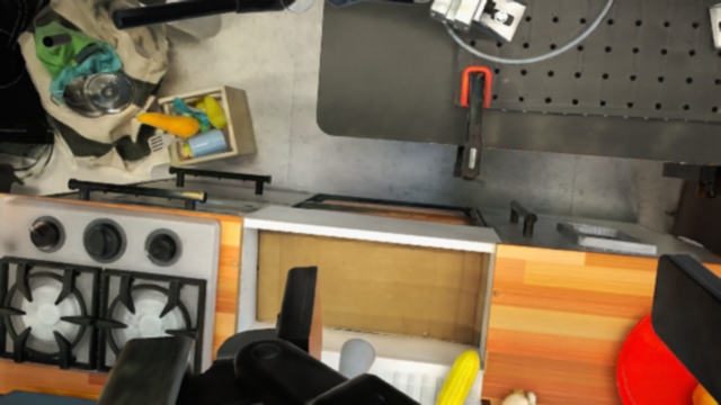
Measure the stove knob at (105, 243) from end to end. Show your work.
True size ≈ 4.8 cm
Endpoints: (90, 227), (116, 254)
Size in the image = √((116 - 90)² + (254 - 227)²) = 37 px
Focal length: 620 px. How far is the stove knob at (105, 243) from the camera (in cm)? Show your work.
Distance from the camera = focal length · true size / size in the image = 620 · 4.8 / 37 = 80.4 cm
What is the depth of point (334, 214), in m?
0.92
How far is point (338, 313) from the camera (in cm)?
89.3
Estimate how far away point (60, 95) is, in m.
1.25
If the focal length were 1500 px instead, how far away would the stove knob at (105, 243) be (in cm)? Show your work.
Distance from the camera = focal length · true size / size in the image = 1500 · 4.8 / 37 = 194.6 cm
